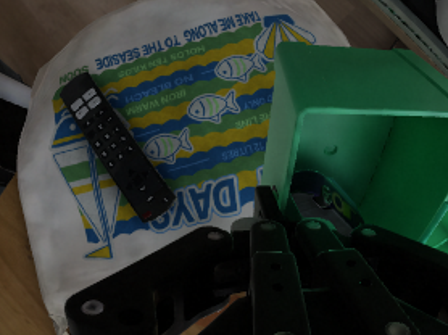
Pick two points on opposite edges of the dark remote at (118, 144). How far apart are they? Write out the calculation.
Physical size: about 3.5 cm
Edge pixels: (99, 159), (131, 136)
Apparent size = sqrt((131 - 99)^2 + (159 - 136)^2) = 39 px
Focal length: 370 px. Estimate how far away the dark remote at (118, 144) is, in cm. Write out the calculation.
Depth = focal length * physical size / apparent size = 370 * 3.5 / 39 = 33.2 cm
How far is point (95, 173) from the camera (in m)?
0.333
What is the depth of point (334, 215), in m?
0.187
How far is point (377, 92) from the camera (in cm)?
12.3
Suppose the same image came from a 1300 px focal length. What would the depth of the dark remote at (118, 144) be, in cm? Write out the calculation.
Depth = focal length * physical size / apparent size = 1300 * 3.5 / 39 = 116.7 cm
